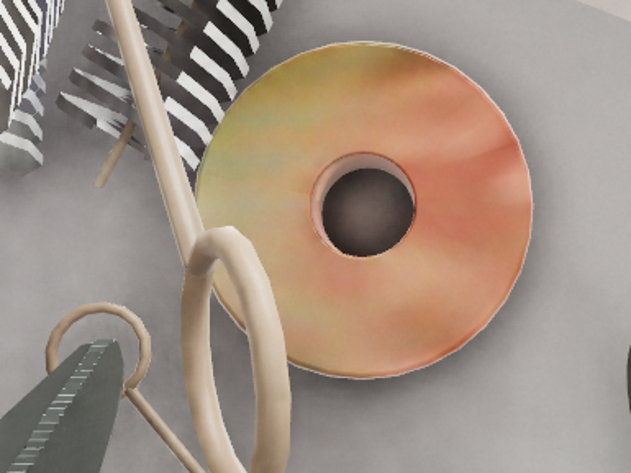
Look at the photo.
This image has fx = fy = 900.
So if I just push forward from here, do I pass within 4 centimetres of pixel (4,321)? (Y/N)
N.
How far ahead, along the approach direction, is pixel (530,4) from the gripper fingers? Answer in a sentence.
Pixel (530,4) lies ahead of the gripper tips, along the gripper axis, by 5.5 centimetres.
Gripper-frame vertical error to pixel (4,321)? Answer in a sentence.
The TCP, moving up or down in the gripper's own frame to center on pixel (4,321), needs to go 1.8 centimetres down.
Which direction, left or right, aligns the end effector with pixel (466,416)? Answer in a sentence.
To bring the tool in line with pixel (466,416), nudge it right.
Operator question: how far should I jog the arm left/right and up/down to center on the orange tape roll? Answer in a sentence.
To line the gripper up with the orange tape roll, it should move 0.9 centimetres to the right and 0.7 centimetres up.
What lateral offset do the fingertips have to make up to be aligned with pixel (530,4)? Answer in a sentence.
Seen from the wrist camera, pixel (530,4) is offset from the fingertips by 2.2 centimetres to the right.
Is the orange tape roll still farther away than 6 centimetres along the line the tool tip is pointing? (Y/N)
N.
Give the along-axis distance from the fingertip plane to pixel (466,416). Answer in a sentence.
Along the tool axis, pixel (466,416) sits beyond the tool tip by 1.8 centimetres.
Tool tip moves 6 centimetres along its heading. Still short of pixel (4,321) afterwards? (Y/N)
N.
